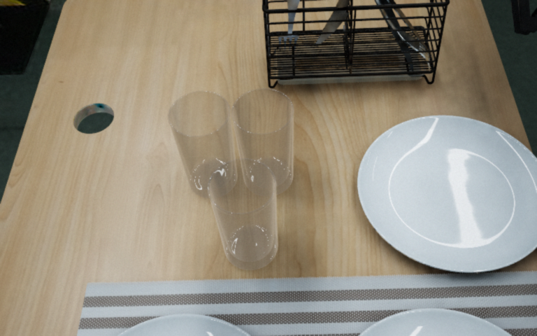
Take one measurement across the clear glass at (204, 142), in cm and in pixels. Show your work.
Physical size ≈ 5.7 cm
Edge pixels: (178, 151), (232, 134)
Size in the image = √((232 - 178)² + (151 - 134)²) = 57 px
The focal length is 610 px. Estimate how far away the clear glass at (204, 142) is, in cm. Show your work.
Distance = focal length × physical size / size in the image = 610 × 5.7 / 57 = 61.0 cm
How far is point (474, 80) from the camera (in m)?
0.762
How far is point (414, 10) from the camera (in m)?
0.849
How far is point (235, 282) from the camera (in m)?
0.609
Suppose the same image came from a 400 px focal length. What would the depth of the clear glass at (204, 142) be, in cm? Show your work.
Distance = focal length × physical size / size in the image = 400 × 5.7 / 57 = 40.0 cm
